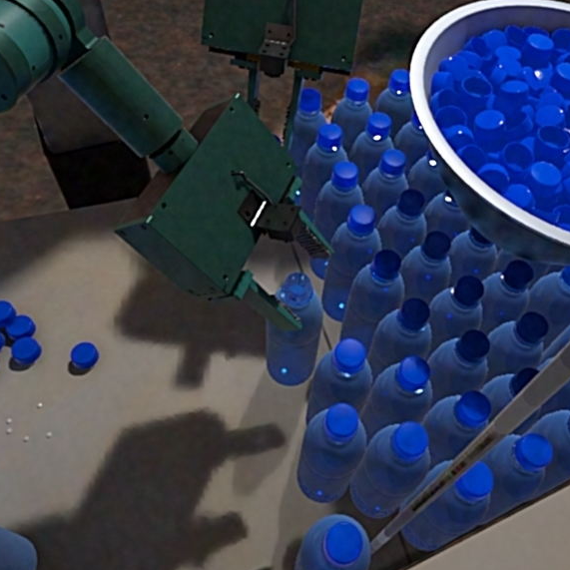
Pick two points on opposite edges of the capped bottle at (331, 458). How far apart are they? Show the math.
Real size: about 5.8 cm
Edges: (300, 449), (358, 466)
Apparent size = sqrt((358 - 300)^2 + (466 - 449)^2) = 60 px
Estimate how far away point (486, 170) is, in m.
0.480
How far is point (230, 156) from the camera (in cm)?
46.8
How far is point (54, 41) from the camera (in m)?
0.351
